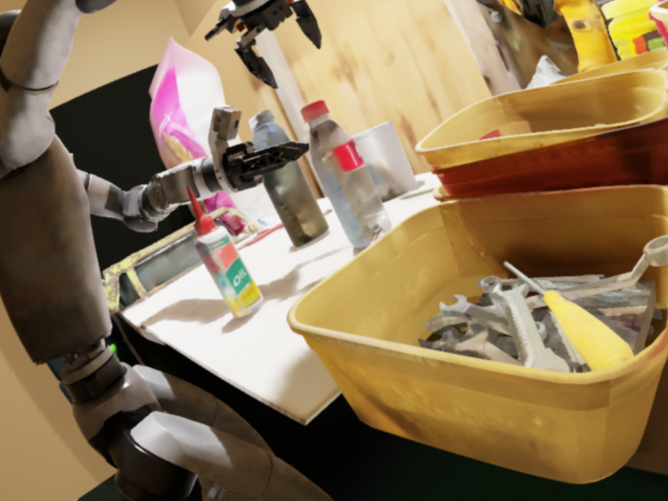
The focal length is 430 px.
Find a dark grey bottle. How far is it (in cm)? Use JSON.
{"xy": [298, 220], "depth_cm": 70.2}
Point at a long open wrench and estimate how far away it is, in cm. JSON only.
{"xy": [522, 316], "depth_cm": 22.7}
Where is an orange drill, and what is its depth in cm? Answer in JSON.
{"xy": [589, 26], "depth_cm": 50.0}
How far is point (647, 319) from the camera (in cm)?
19.5
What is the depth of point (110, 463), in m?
0.440
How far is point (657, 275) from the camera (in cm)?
21.7
